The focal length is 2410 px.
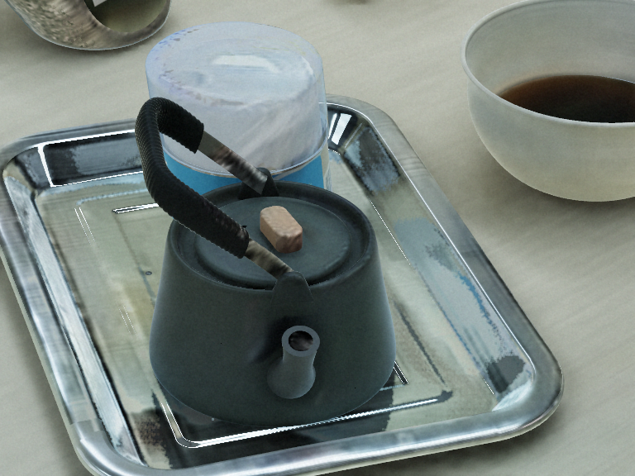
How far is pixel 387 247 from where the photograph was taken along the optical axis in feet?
3.385

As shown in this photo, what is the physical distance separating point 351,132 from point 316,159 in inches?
3.62

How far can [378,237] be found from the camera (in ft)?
3.405

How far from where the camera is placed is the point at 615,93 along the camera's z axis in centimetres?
110.6

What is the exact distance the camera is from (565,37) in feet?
3.654

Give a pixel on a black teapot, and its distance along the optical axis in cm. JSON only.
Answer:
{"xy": [334, 326], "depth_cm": 91.0}

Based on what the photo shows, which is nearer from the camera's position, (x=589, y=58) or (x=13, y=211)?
(x=13, y=211)

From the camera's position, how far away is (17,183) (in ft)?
3.464

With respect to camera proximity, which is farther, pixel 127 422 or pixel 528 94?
pixel 528 94

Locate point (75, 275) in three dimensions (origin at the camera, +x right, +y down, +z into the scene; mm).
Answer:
(-101, 16, 1010)

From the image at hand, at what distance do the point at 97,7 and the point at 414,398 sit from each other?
0.313 m

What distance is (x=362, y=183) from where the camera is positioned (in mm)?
1073

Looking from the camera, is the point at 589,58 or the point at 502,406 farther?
the point at 589,58

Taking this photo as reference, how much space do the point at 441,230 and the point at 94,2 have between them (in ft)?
0.778

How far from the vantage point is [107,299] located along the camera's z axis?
99.5 centimetres

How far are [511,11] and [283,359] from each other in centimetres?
27.5

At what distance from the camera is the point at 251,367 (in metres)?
0.909

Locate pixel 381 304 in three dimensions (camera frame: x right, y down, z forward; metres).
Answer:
(0.025, 0.026, 0.933)
